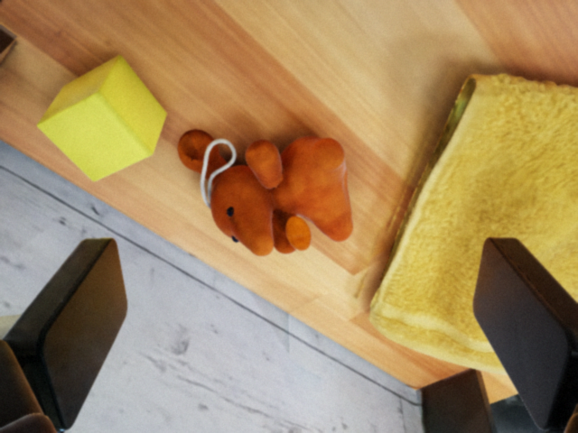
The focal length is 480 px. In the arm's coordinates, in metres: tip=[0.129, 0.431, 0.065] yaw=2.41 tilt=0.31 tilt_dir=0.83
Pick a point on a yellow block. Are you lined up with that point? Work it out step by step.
Yellow block: pixel (87, 112)
Going straight down, the gripper lands at: (296, 80)
Error right in the picture ~ -0.072 m
Error up in the picture ~ 0.004 m
Picture right, in the arm's axes = (cos(yaw), sin(yaw)) = (cos(2.41), sin(2.41)) = (-0.744, 0.668)
Picture up, in the arm's axes = (-sin(yaw), cos(yaw)) = (-0.668, -0.744)
Move = error right * picture right + error up * picture up = -0.072 * (-0.744, 0.668) + 0.004 * (-0.668, -0.744) = (0.051, -0.051) m
Goal = tip + move = (0.129, 0.431) + (0.051, -0.051) = (0.180, 0.380) m
Distance to move = sqrt(0.051**2 + (-0.051)**2) = 0.072 m
Lined up (within 0.02 m)? 0.072 >= 0.02, so no
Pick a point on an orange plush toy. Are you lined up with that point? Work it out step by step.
Orange plush toy: pixel (302, 170)
Going straight down, the gripper lands at: (296, 80)
Error right in the picture ~ 0.002 m
Error up in the picture ~ -0.025 m
Picture right, in the arm's axes = (cos(yaw), sin(yaw)) = (cos(2.41), sin(2.41)) = (-0.744, 0.668)
Picture up, in the arm's axes = (-sin(yaw), cos(yaw)) = (-0.668, -0.744)
Move = error right * picture right + error up * picture up = 0.002 * (-0.744, 0.668) + (-0.025) * (-0.668, -0.744) = (0.015, 0.020) m
Goal = tip + move = (0.129, 0.431) + (0.015, 0.020) = (0.144, 0.451) m
Distance to move = sqrt(0.015**2 + 0.020**2) = 0.025 m
Lined up (within 0.02 m)? 0.025 >= 0.02, so no
